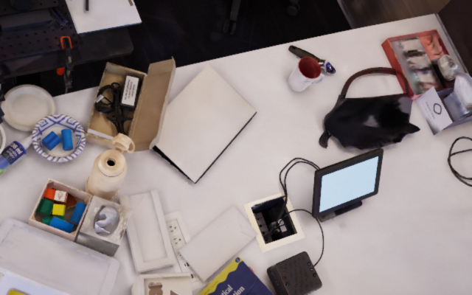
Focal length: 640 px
- 0.6 feet of clearance, enough for the container seen at (99, 227)?
= Yep
- Would you say the white rectangular panel seen at (207, 243) is wider than 0.5 feet?
= Nope
- Please tell me the depth of the container seen at (99, 227) as seen from the camera. Report lengths in feet. Leave out the unit.
= 5.5
- Quick check: how far is the white rectangular panel seen at (207, 243) from the container seen at (99, 227)? Report lengths in feet. Leave out the unit.
= 1.2
